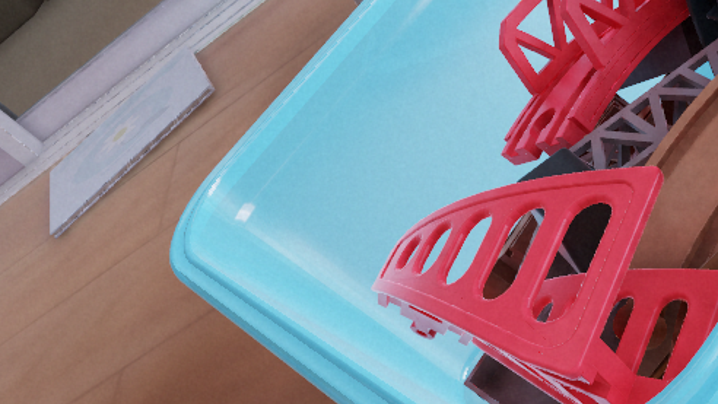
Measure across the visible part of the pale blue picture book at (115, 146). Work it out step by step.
Actual size ~ 22.9 cm
Edge pixels: (49, 208), (201, 67)
Size in pixels = sqrt((201 - 49)**2 + (208 - 67)**2) = 207 px
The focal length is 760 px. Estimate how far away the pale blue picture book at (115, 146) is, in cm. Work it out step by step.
Depth = focal length * actual size / size in pixels = 760 * 22.9 / 207 = 84.1 cm
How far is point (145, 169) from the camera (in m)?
0.773
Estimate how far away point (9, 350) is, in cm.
68.2
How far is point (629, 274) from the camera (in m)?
0.206
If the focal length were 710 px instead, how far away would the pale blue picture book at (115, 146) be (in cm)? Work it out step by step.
Depth = focal length * actual size / size in pixels = 710 * 22.9 / 207 = 78.5 cm
